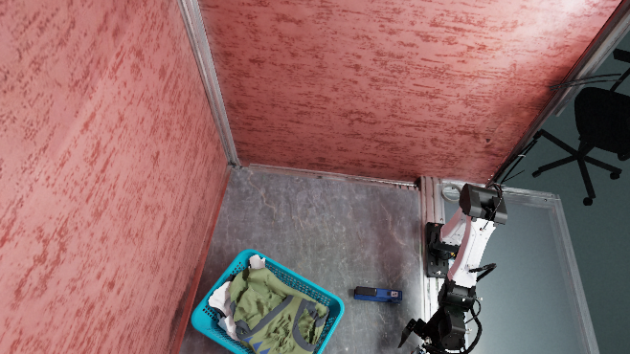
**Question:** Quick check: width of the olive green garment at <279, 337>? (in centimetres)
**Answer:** 20

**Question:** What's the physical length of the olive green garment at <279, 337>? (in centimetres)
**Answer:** 29

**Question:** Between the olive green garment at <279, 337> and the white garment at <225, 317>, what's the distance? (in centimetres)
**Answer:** 17

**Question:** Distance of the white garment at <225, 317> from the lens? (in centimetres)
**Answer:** 105

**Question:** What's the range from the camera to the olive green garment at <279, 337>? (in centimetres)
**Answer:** 100

